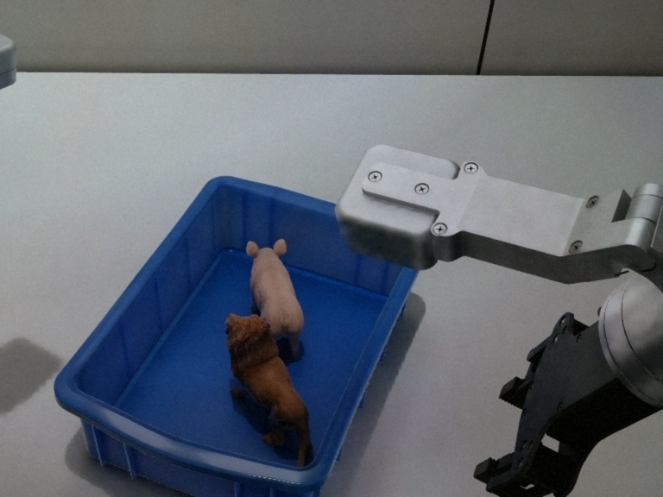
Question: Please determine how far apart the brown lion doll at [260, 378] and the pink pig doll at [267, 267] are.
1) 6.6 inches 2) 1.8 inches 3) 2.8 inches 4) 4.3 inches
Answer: 4) 4.3 inches

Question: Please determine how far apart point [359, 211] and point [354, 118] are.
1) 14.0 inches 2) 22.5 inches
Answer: 2) 22.5 inches

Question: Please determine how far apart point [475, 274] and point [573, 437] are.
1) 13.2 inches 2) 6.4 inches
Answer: 1) 13.2 inches

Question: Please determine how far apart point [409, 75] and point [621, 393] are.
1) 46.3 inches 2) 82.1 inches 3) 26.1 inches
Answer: 3) 26.1 inches

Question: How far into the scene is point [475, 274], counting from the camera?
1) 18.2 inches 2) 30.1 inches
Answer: 2) 30.1 inches

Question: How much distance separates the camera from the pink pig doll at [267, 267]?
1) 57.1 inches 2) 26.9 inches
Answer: 2) 26.9 inches

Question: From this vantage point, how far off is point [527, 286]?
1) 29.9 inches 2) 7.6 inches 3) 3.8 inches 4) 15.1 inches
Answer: 1) 29.9 inches

